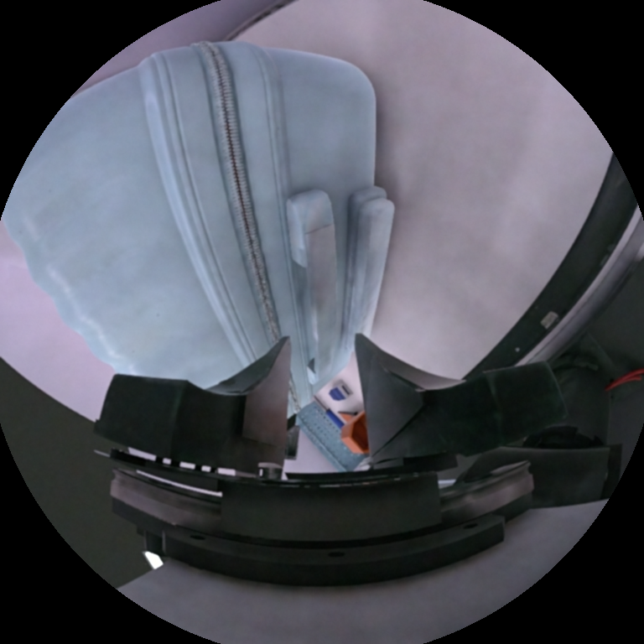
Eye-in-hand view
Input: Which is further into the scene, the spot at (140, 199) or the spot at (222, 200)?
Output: The spot at (222, 200).
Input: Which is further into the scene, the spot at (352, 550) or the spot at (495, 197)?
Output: The spot at (495, 197).
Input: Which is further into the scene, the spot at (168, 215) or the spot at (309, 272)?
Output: The spot at (309, 272).
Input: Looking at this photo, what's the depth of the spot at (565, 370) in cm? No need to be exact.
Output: 9 centimetres.
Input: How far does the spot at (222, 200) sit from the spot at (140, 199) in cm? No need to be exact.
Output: 4 centimetres.
